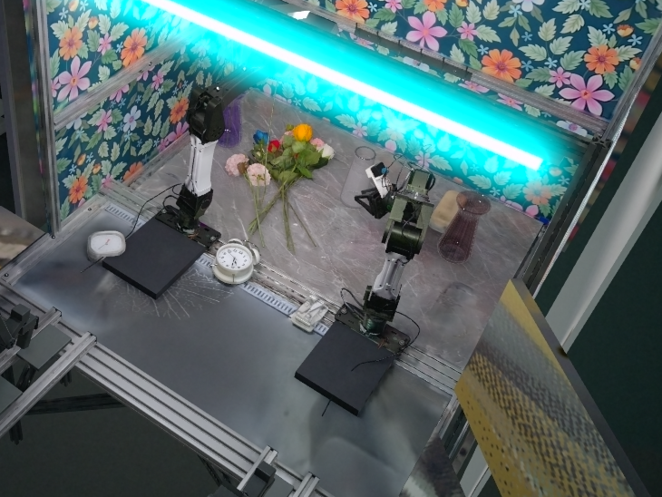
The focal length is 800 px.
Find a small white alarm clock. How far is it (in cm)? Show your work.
Position in the image: (101, 244)
Opposite edges: (87, 247), (124, 247)
Span in the image = 124 - 87 = 37 px
Actual span: about 10.7 cm
Depth = focal length * actual span / span in the image = 800 * 10.7 / 37 = 231.4 cm
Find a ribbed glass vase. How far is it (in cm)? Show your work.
Position in the image: (469, 206)
Opposite edges: (449, 261), (477, 192)
Span in the image = sqrt((477 - 449)^2 + (261 - 192)^2) = 74 px
Actual span: about 22.6 cm
Depth = focal length * actual span / span in the image = 800 * 22.6 / 74 = 244.3 cm
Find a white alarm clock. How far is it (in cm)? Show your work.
Position in the image: (238, 270)
Opposite edges: (217, 250), (252, 272)
Span in the image = sqrt((252 - 217)^2 + (272 - 250)^2) = 41 px
Actual span: about 11.8 cm
Depth = focal length * actual span / span in the image = 800 * 11.8 / 41 = 230.2 cm
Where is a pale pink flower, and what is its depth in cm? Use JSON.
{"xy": [253, 174], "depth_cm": 256.4}
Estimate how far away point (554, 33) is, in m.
2.246
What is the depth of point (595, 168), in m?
1.252
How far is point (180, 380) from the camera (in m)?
2.007
